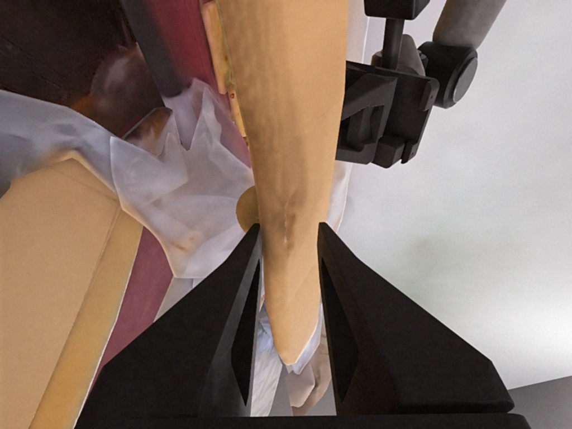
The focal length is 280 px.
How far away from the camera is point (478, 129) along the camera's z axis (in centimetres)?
109.8

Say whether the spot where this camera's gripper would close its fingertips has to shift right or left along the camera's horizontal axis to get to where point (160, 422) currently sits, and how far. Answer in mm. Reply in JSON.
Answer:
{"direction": "left", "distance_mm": 20}

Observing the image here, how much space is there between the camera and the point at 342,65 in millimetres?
108

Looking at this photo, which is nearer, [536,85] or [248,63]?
[248,63]

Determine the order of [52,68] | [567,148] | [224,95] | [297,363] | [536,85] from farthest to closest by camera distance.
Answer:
1. [297,363]
2. [567,148]
3. [536,85]
4. [52,68]
5. [224,95]

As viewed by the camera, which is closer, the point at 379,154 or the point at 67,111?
the point at 379,154

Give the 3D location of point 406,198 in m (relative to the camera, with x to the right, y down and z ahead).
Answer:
(0.655, -0.089, 1.492)

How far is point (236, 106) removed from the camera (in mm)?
474

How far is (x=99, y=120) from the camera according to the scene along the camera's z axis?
93.4 cm

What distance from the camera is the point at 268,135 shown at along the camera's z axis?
78 millimetres

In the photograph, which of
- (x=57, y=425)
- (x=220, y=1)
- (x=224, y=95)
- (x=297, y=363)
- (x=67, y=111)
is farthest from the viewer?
(x=297, y=363)

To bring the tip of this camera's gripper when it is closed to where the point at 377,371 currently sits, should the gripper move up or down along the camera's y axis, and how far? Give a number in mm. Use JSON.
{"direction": "down", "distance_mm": 21}

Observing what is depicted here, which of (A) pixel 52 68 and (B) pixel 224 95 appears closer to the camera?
(B) pixel 224 95

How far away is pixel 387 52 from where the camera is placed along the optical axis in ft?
0.726

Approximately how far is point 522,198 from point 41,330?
5.519 feet

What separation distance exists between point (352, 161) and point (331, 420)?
7.88 inches

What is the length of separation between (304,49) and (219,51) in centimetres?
42.1

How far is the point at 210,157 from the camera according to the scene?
0.466 metres

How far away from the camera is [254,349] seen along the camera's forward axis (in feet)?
0.325

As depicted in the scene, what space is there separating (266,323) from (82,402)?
1.300 m

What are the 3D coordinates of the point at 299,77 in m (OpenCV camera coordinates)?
(0.004, -0.041, 0.082)

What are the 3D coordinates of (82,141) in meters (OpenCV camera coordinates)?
(-0.242, -0.087, 0.327)

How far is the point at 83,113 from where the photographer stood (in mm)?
878

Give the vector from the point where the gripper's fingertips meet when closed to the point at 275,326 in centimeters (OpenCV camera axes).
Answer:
(-0.8, 5.7, 4.0)

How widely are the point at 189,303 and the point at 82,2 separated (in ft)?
3.733

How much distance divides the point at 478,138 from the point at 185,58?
1.166 meters

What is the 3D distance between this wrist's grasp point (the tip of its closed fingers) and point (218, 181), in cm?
43.3
